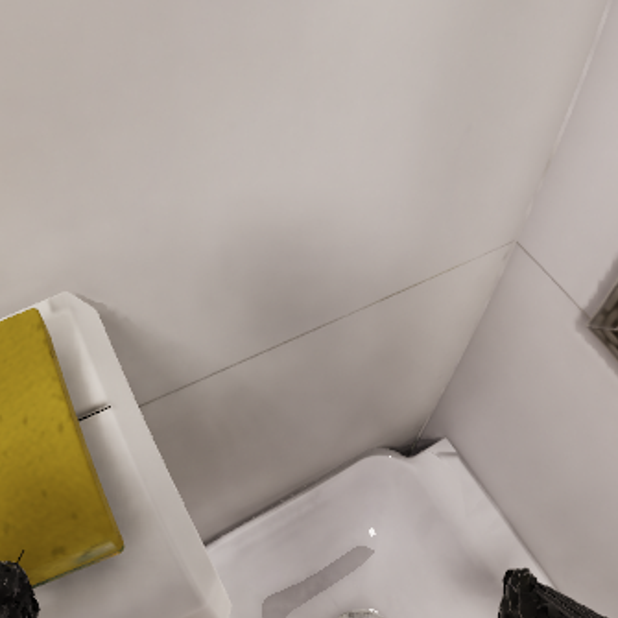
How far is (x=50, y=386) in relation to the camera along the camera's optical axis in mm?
141

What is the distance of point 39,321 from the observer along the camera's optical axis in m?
0.153

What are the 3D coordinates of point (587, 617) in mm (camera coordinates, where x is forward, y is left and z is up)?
(67, -40, -43)

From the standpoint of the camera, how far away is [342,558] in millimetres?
572

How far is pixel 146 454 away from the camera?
0.513ft

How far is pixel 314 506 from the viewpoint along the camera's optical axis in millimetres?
548

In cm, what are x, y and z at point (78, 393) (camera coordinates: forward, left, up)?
(16.1, 6.8, -2.5)

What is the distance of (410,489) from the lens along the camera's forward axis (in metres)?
0.562

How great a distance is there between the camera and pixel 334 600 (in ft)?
1.806

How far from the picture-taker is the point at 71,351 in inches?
6.75

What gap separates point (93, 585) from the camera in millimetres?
134

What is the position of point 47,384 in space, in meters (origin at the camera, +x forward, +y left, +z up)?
(0.141, 0.069, -0.020)

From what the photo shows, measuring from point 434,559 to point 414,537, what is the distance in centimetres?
3.3

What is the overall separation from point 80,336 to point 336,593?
487 millimetres
